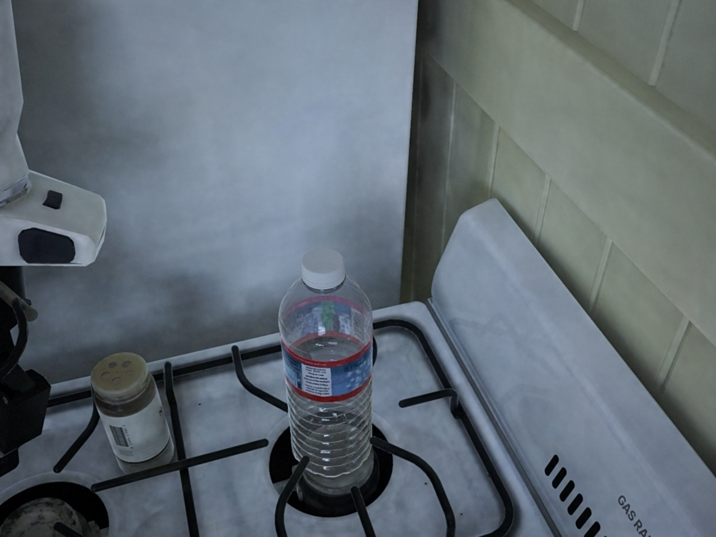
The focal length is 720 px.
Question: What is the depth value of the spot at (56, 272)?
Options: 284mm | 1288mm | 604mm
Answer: 604mm

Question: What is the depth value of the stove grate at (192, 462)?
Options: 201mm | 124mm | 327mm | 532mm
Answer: 532mm

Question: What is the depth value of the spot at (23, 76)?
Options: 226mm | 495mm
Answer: 495mm

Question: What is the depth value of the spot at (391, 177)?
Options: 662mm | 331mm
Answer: 662mm

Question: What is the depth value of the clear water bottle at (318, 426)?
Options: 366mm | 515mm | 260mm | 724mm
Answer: 515mm

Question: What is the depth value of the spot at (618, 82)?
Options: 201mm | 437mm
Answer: 437mm

